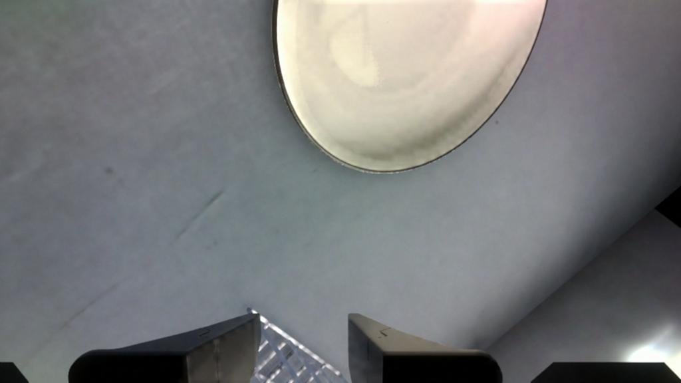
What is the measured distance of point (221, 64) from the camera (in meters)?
0.278

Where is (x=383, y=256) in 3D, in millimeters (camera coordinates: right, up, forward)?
(31, -46, 407)

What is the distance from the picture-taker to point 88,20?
238 millimetres

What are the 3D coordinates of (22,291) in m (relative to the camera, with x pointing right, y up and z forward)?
(-0.153, -0.048, 0.275)

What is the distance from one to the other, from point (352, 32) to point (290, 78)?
0.158ft

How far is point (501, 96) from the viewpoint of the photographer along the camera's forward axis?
1.164 ft

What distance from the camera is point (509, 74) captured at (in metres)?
0.354

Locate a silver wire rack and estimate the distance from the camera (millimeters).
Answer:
(268, 323), 369 millimeters

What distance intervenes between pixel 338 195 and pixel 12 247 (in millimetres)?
179

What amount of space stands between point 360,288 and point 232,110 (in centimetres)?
17.6

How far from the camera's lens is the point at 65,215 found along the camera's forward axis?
269 millimetres

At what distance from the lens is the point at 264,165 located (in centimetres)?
31.8

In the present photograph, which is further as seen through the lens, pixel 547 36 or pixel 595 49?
pixel 595 49

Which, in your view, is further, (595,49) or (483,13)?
(595,49)

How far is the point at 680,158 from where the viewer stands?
59.6 cm

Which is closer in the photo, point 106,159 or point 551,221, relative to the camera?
point 106,159

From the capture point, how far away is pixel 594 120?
18.75 inches

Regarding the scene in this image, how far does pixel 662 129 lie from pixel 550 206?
0.152 metres
